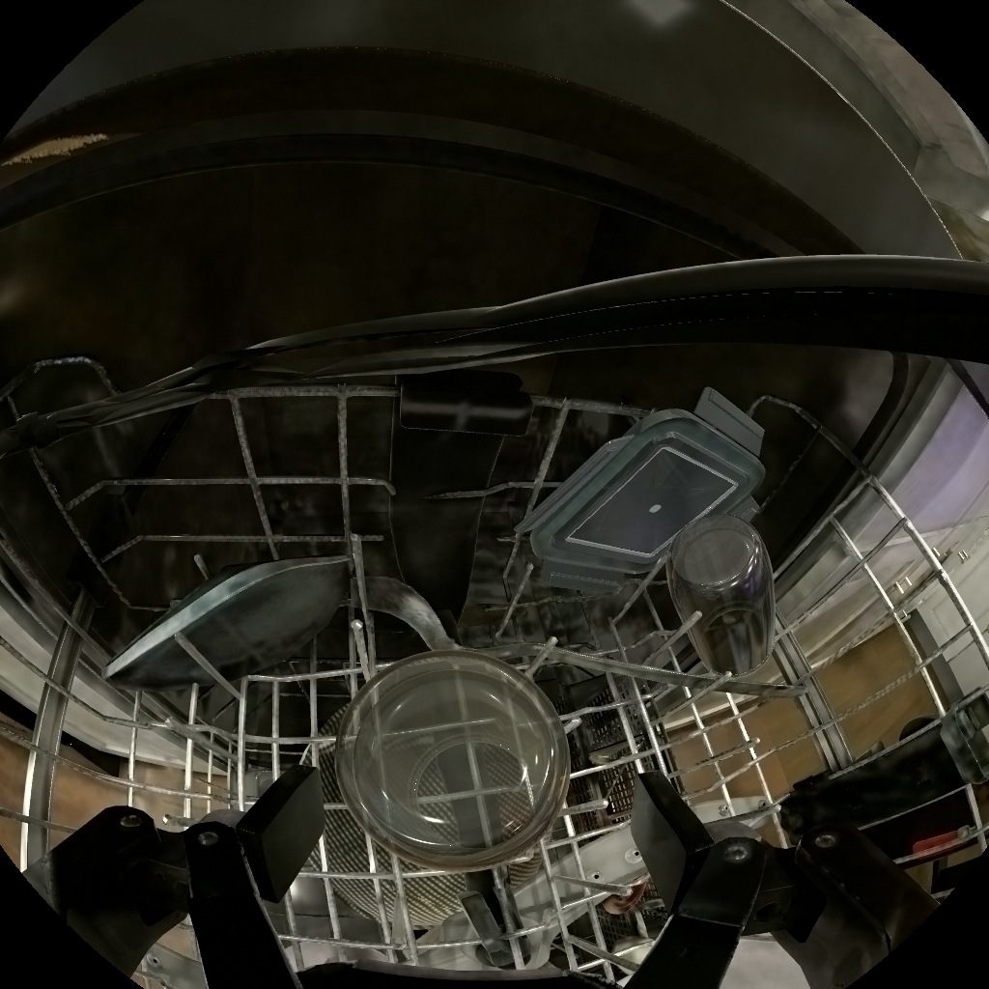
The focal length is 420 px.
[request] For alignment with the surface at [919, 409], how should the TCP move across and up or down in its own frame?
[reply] You'd move 12.1in right and 6.1in up.
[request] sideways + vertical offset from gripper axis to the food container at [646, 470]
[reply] You'd move 3.8in right and 4.6in up.
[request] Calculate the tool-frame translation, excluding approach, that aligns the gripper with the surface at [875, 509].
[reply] Shift 12.0in right and 3.6in up.
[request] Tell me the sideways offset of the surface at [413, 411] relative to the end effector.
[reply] For the surface at [413, 411]: 1.3in left.
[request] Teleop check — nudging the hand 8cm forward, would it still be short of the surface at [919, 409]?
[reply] no
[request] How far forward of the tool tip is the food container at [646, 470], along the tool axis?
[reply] Roughly 4.9in ahead of the tips.
